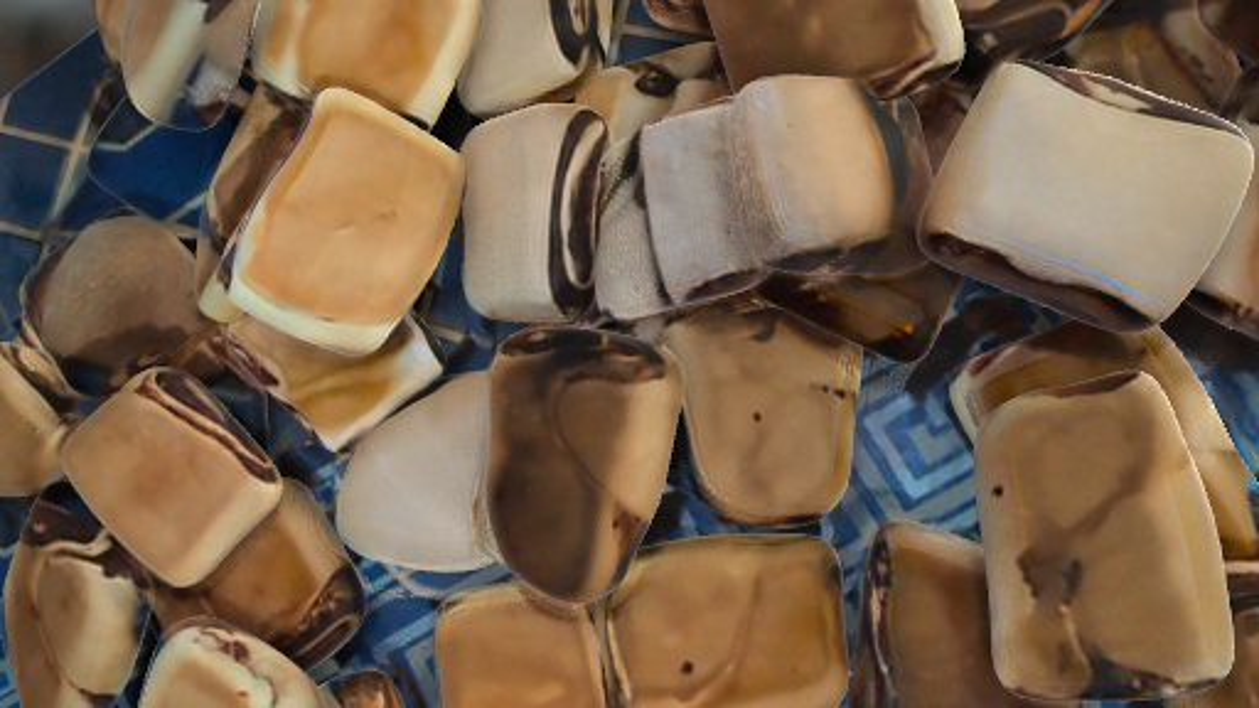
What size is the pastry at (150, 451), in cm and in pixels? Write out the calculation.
Physical size ≈ 10.6 cm
Endpoints: (105, 401), (235, 545)
Size in pixels = √((235 − 105)² + (545 − 401)²) = 194 px
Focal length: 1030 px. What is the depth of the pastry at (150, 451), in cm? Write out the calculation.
Distance from the camera = focal length × physical size ÷ size in pixels = 1030 × 10.6 ÷ 194 = 56.3 cm
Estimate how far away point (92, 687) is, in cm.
55.4
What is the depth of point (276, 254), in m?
0.512
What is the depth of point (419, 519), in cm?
51.6
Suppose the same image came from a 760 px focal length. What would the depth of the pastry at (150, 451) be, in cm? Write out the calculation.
Distance from the camera = focal length × physical size ÷ size in pixels = 760 × 10.6 ÷ 194 = 41.5 cm
